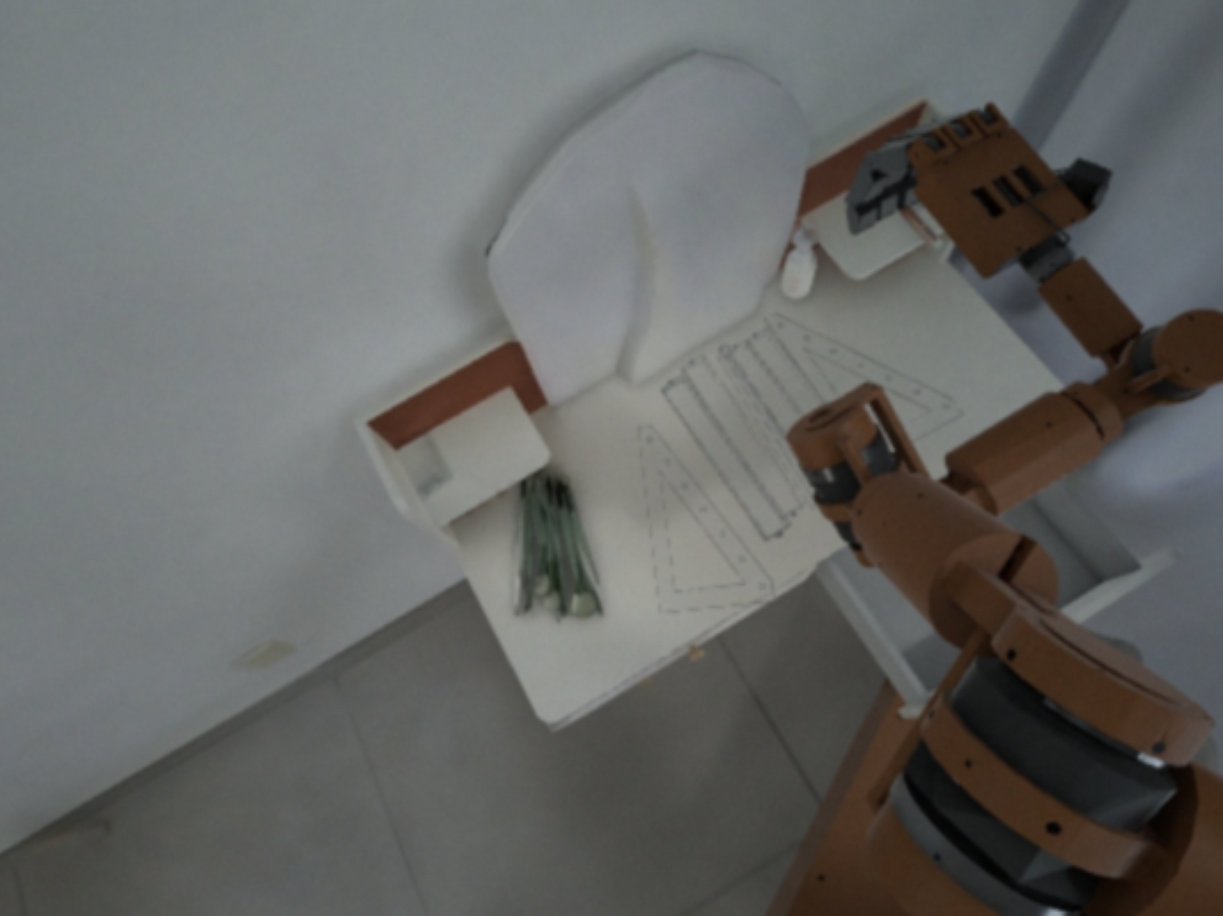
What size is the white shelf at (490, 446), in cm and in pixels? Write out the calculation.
True span: about 16.7 cm
Edge pixels: (415, 490), (532, 422)
Span in pixels = sqrt((532 - 415)^2 + (490 - 422)^2) = 135 px
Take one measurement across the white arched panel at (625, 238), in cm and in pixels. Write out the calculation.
True span: about 38.7 cm
Edge pixels: (505, 314), (809, 122)
Span in pixels = sqrt((809 - 505)^2 + (314 - 122)^2) = 360 px
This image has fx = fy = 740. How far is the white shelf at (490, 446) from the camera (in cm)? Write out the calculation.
Distance = focal length * true span / span in pixels = 740 * 16.7 / 135 = 91.5 cm
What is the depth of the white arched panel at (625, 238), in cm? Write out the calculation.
Distance = focal length * true span / span in pixels = 740 * 38.7 / 360 = 79.6 cm
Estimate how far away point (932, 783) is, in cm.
38.1
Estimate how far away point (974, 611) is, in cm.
42.9
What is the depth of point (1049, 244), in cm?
72.5
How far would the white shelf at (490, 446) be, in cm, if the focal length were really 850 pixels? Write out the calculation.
Distance = focal length * true span / span in pixels = 850 * 16.7 / 135 = 105.1 cm
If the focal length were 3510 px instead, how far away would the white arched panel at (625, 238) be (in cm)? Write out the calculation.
Distance = focal length * true span / span in pixels = 3510 * 38.7 / 360 = 377.3 cm
